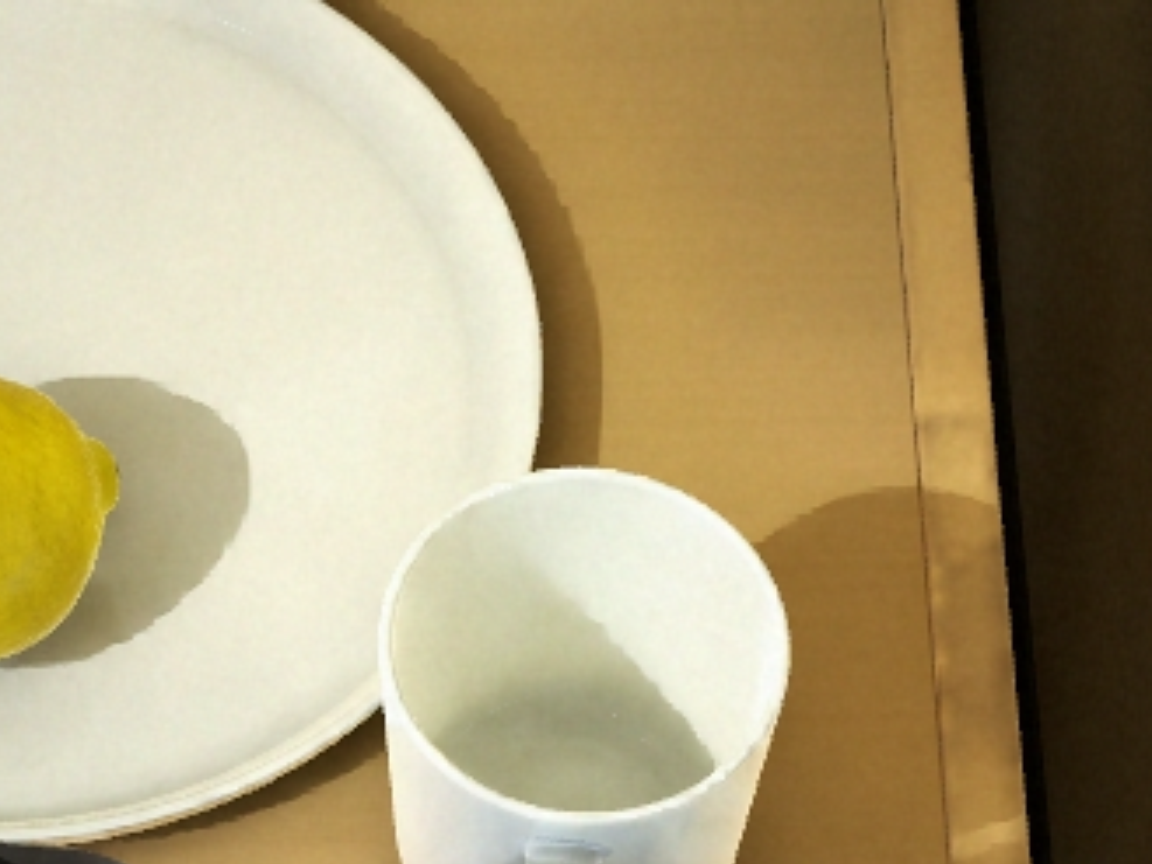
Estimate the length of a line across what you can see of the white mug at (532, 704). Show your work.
Actual size ≈ 8.7 cm
Opposite edges: (381, 691), (773, 725)
Size in pixels = √((773 - 381)² + (725 - 691)²) = 393 px
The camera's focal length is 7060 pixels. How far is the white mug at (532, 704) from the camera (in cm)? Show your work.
Depth = focal length · actual size / size in pixels = 7060 · 8.7 / 393 = 156.3 cm
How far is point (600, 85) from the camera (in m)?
1.773
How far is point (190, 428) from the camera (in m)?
1.710
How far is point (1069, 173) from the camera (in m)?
2.305
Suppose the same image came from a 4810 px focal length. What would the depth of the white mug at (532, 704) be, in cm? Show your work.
Depth = focal length · actual size / size in pixels = 4810 · 8.7 / 393 = 106.5 cm
